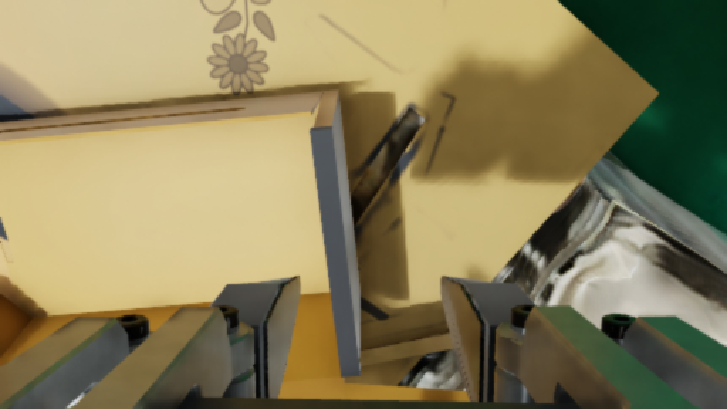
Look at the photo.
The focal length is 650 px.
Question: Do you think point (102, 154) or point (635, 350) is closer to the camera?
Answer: point (635, 350)

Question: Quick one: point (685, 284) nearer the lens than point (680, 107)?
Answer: yep

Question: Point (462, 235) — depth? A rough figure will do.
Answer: 0.27 metres

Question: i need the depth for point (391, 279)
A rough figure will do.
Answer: 0.28 metres

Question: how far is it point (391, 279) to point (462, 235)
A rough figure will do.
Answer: 0.04 metres

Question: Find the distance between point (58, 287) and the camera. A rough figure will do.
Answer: 0.28 metres

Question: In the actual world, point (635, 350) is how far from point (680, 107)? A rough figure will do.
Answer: 0.38 metres

